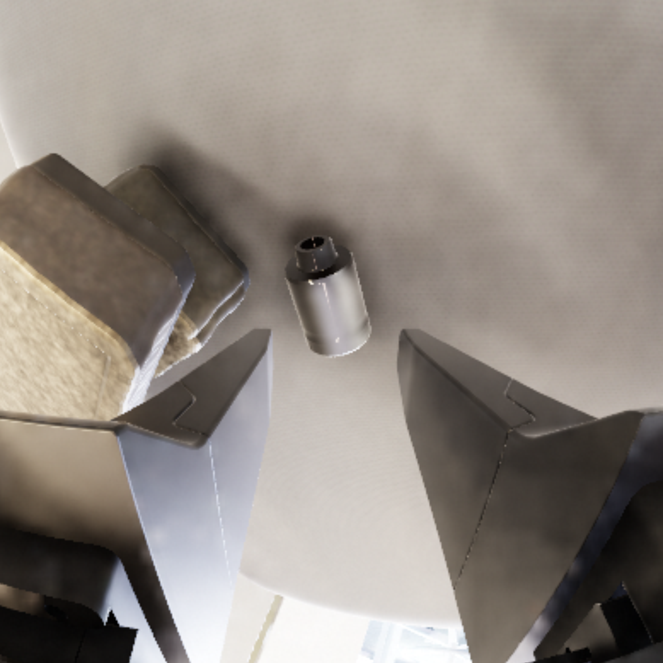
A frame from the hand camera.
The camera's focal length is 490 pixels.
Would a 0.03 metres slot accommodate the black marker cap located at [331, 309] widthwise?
yep
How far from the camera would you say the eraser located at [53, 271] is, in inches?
About 3.2 inches.
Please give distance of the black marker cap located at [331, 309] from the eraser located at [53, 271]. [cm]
6.5 centimetres or so.
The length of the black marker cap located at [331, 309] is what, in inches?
around 1.3 inches
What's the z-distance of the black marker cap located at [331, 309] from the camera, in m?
Its depth is about 0.118 metres.
